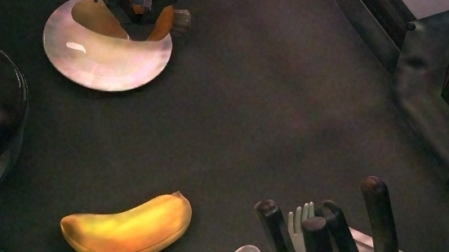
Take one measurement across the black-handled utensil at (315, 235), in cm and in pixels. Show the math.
True span ≈ 1.5 cm
Edge pixels: (303, 238), (329, 233)
Apparent span = sqrt((329 - 303)^2 + (238 - 233)^2) = 26 px
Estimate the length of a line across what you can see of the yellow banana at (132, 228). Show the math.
True span ≈ 8.6 cm
Edge pixels: (68, 243), (190, 216)
Apparent span = sqrt((190 - 68)^2 + (243 - 216)^2) = 125 px
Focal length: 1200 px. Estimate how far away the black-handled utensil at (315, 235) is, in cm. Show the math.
Distance = focal length * true span / apparent span = 1200 * 1.5 / 26 = 69.2 cm
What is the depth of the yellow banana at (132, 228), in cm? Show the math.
Distance = focal length * true span / apparent span = 1200 * 8.6 / 125 = 82.6 cm
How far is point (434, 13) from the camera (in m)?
1.036
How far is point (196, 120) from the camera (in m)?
0.916
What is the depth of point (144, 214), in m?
0.814
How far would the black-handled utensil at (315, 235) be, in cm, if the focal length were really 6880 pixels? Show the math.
Distance = focal length * true span / apparent span = 6880 * 1.5 / 26 = 396.9 cm
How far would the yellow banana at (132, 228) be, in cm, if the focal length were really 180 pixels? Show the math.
Distance = focal length * true span / apparent span = 180 * 8.6 / 125 = 12.4 cm
